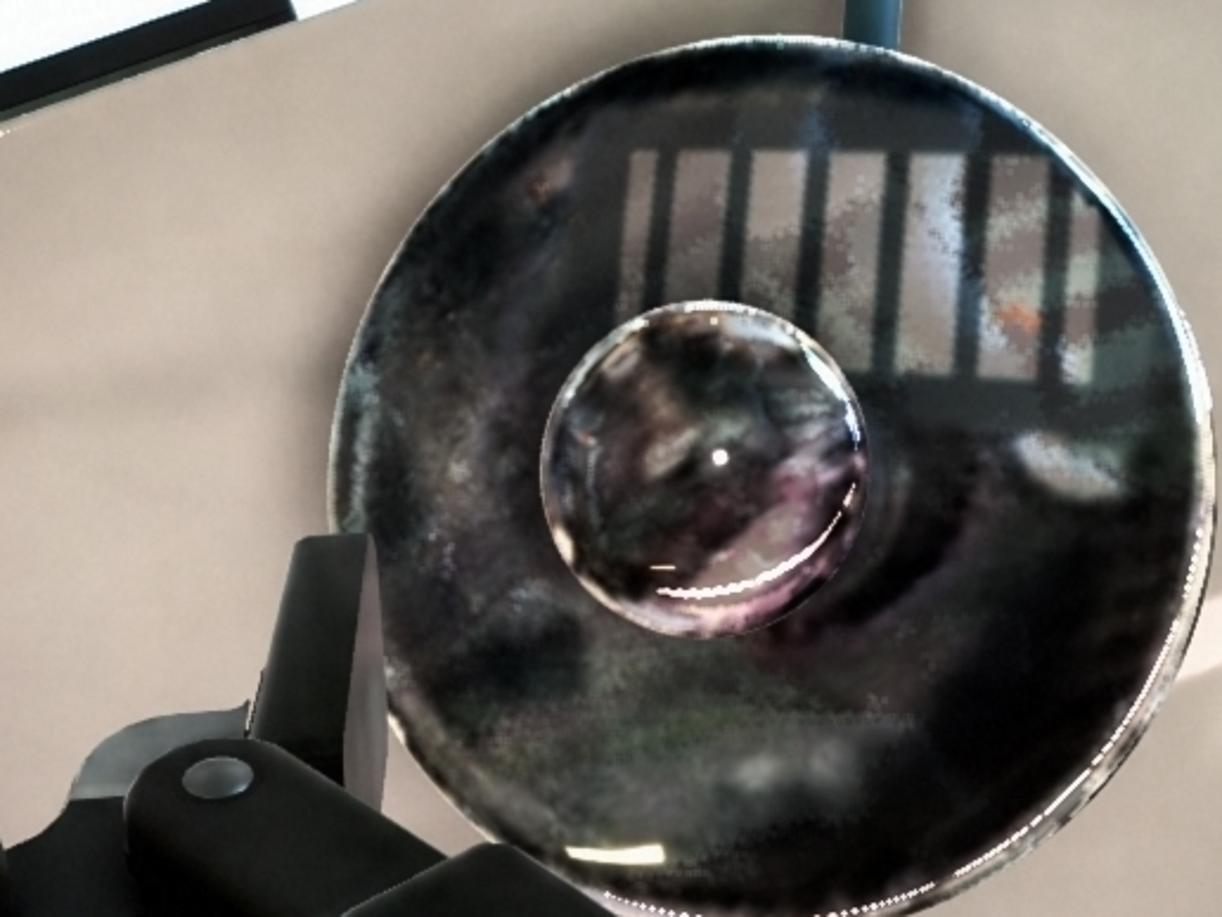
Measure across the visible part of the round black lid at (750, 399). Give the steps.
Real size ≈ 12.6 cm
Endpoints: (643, 57), (911, 914)
Size in pixels = √((911 − 643)² + (914 − 57)²) = 898 px
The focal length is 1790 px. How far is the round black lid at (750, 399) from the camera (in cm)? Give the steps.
Distance from the camera = focal length × real size ÷ size in pixels = 1790 × 12.6 ÷ 898 = 25.1 cm
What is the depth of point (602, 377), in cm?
23.2
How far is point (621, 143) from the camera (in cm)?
25.8
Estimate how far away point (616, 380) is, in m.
0.23
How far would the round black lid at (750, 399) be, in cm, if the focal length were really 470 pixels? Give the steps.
Distance from the camera = focal length × real size ÷ size in pixels = 470 × 12.6 ÷ 898 = 6.6 cm
